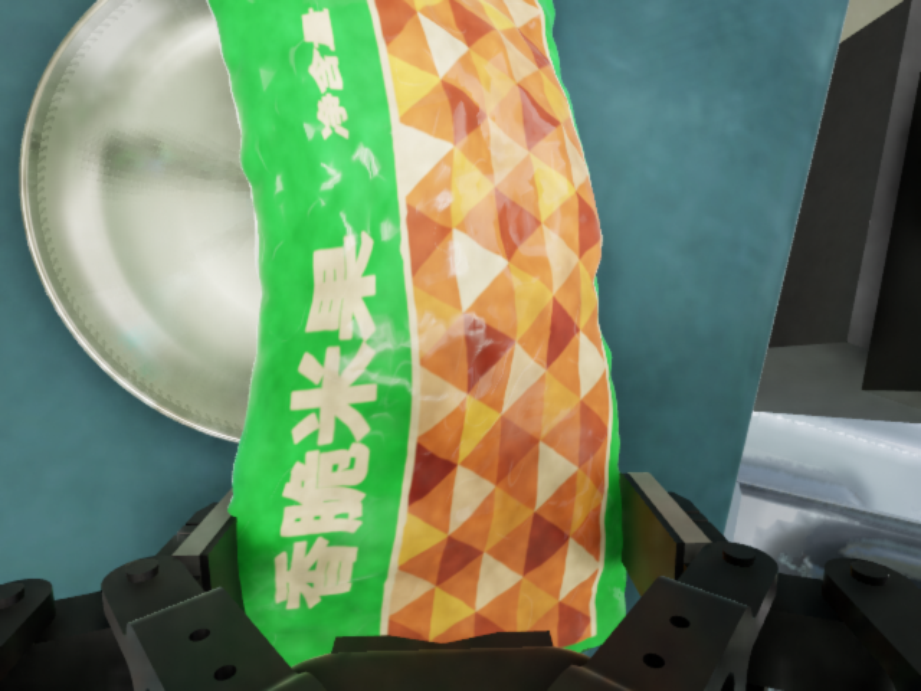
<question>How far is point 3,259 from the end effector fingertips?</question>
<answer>Point 3,259 is located 13.0 centimeters from the end effector's fingertips.</answer>
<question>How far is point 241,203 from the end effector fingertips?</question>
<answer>Point 241,203 is located 9.9 centimeters from the end effector's fingertips.</answer>
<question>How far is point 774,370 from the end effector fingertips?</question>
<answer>Point 774,370 is located 20.8 centimeters from the end effector's fingertips.</answer>
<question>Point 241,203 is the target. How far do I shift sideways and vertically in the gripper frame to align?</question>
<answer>The sideways and vertical offset from the gripper's axis to point 241,203 is 5.7 centimeters left and 7.7 centimeters up.</answer>
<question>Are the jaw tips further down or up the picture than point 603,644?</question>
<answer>The jaw tips are further up in the picture.</answer>
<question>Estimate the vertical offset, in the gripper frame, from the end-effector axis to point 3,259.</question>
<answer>The gripper's vertical error to point 3,259, expressed in its own frame, is 6.2 centimeters up.</answer>
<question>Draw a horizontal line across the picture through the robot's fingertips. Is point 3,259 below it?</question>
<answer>No.</answer>
